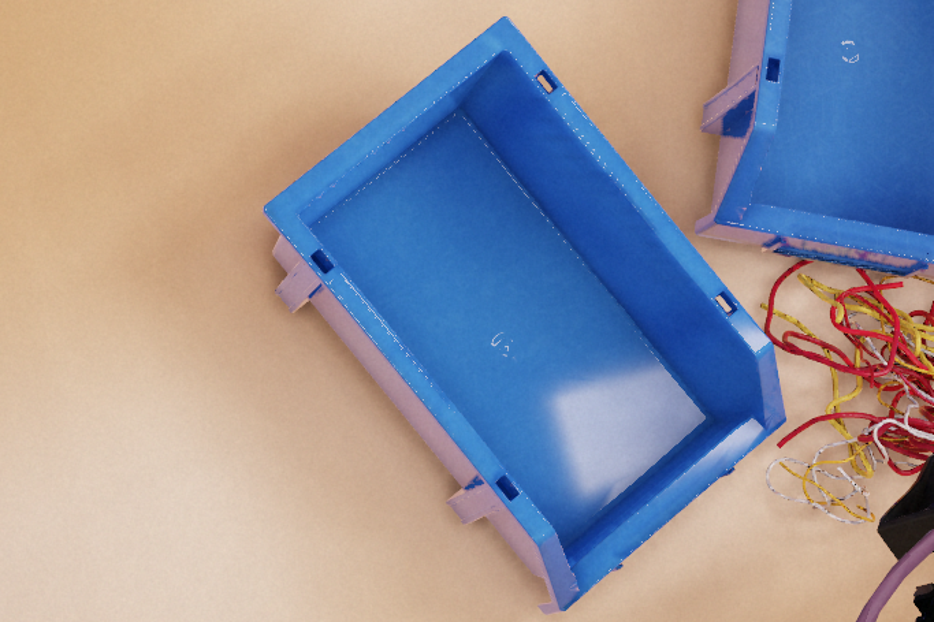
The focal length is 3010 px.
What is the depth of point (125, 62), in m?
1.52
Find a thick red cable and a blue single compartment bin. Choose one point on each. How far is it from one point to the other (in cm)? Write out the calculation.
Thick red cable: pixel (886, 304), depth ~ 151.9 cm
Blue single compartment bin: pixel (416, 246), depth ~ 152.6 cm
Gap across the image ~ 24.0 cm
Depth gap = 152.6 - 151.9 = 0.7 cm
Total distance = sqrt(gap across the image**2 + depth gap**2) = sqrt(24.0**2 + 0.7**2) = 24.0 cm
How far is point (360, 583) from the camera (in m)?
1.50
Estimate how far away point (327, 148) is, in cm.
152.9
